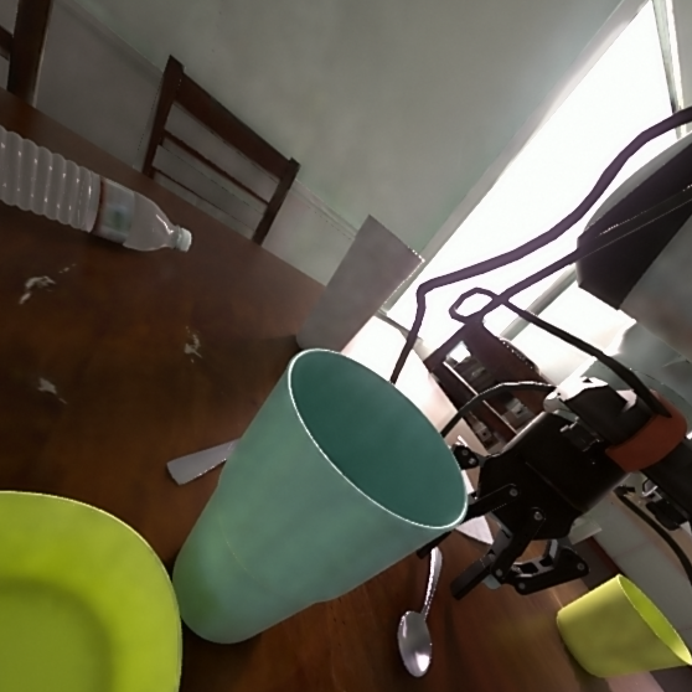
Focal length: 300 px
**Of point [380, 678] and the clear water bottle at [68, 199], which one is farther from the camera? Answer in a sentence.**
Of the clear water bottle at [68, 199] and point [380, 678], the more distant from the viewpoint is the clear water bottle at [68, 199].

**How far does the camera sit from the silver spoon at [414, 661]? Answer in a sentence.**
The image puts the silver spoon at [414, 661] at a depth of 17.0 cm.

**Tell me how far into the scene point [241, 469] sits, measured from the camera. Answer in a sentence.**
The estimated depth of point [241, 469] from the camera is 9.9 cm.

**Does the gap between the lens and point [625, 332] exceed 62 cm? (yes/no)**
No.

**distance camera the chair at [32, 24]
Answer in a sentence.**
Measured from the camera, the chair at [32, 24] is 67.4 cm away.

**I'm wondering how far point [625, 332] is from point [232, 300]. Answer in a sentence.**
Point [625, 332] lies at a distance from point [232, 300] of about 44.6 cm.

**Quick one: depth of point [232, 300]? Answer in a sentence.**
The z-distance from the camera to point [232, 300] is 44.5 cm.

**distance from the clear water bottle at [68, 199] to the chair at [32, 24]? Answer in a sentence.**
The straight-line distance between the clear water bottle at [68, 199] and the chair at [32, 24] is 67.1 cm.

